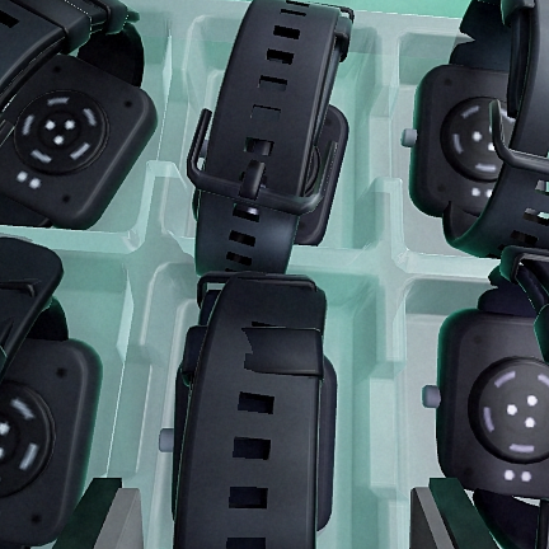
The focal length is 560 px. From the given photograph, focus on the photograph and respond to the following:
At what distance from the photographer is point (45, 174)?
0.480ft

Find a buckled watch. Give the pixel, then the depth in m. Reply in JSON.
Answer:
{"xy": [277, 365], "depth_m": 0.089}

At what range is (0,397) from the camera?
12.4cm

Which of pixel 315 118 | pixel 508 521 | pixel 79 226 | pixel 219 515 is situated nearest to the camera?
pixel 219 515

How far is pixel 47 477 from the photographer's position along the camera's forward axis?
124 mm

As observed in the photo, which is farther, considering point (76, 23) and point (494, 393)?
point (494, 393)

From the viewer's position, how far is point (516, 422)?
13.4 cm

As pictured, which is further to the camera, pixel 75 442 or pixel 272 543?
pixel 75 442

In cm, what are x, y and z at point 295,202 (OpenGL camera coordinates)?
(0.4, 1.4, -10.5)

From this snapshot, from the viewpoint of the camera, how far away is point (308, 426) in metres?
0.086

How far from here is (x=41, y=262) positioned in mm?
112

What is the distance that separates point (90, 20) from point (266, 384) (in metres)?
0.084

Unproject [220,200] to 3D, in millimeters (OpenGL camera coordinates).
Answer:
(-11, 15, -110)

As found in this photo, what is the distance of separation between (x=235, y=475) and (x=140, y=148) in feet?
0.334

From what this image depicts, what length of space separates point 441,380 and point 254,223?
6.3 centimetres

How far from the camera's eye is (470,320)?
135 mm

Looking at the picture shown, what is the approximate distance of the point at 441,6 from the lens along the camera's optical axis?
186mm

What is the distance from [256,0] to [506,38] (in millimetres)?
77
